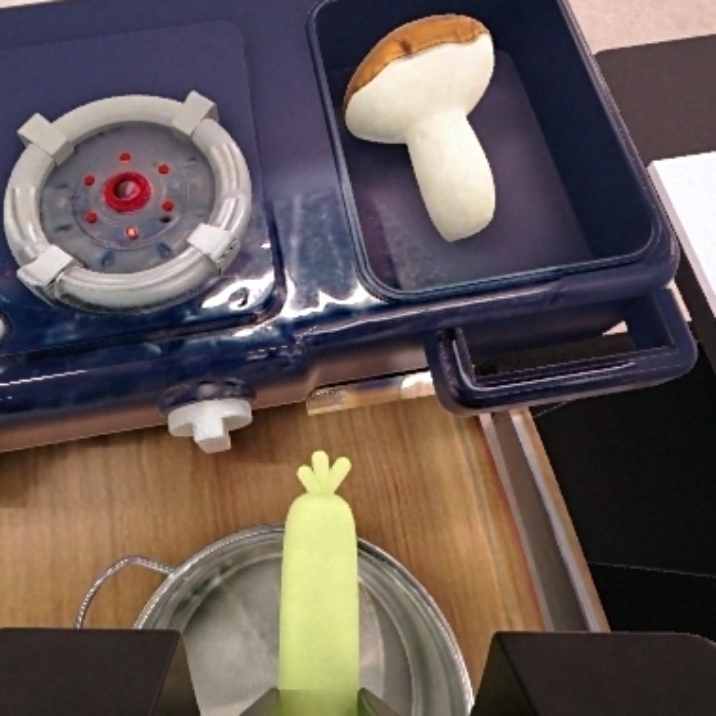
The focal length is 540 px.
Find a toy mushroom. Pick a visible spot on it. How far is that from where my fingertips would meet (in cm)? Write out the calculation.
Where the fingertips would meet: at (315, 702), depth ≈ 14.2 cm
Toy mushroom: at (414, 85), depth ≈ 19.1 cm
Ahead = object depth - fingertip depth = 19.1 - 14.2 = 4.9 cm
Right of the fingertips ≈ 3.8 cm
Down from the fingertips ≈ -18.4 cm
Total distance = sqrt(ahead^2 + right^2 + down^2) = sqrt(4.9^2 + 3.8^2 + (-18.4)^2) = 19.4 cm
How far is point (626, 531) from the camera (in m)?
0.519
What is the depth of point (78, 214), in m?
0.178
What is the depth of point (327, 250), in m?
0.179
